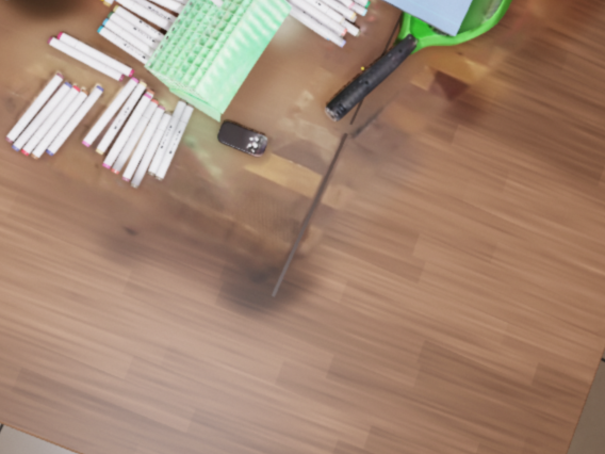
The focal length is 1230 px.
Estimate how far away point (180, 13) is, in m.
2.241
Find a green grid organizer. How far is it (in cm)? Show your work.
Location: (248, 17)
Endpoints: (181, 12), (256, 61)
Size in the image = sqrt((256 - 181)**2 + (61 - 12)**2) = 90 px
Real size ~ 16.6 cm
Distance from the camera = focal length * real size / size in the image = 1230 * 16.6 / 90 = 226.9 cm
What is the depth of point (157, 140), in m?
2.256
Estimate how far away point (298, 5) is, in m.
2.327
